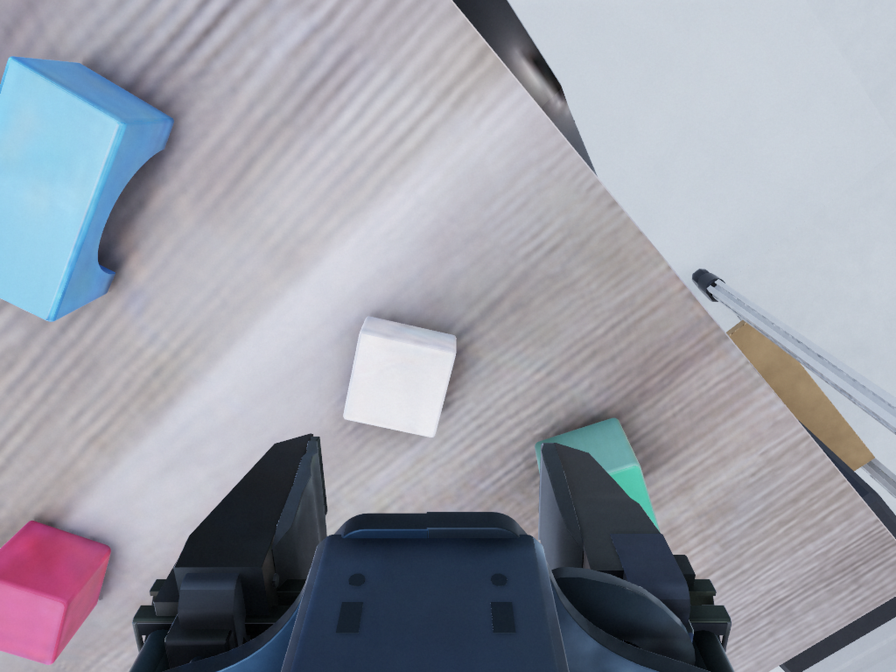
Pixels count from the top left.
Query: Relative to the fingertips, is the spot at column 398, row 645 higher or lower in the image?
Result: lower
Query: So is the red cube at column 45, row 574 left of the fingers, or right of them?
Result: left
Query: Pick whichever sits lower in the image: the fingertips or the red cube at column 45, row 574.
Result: the red cube at column 45, row 574
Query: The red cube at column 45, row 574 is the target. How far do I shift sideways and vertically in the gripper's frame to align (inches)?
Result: left: 5.1in, down: 2.4in
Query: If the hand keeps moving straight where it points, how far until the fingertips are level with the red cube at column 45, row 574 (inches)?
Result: 1.5in
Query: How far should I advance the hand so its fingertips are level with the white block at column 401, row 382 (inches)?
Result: 1.7in
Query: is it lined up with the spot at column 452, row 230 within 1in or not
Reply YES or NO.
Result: NO
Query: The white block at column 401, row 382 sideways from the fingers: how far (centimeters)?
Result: left: 1.0cm
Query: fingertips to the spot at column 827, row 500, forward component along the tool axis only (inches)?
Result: 2.2in
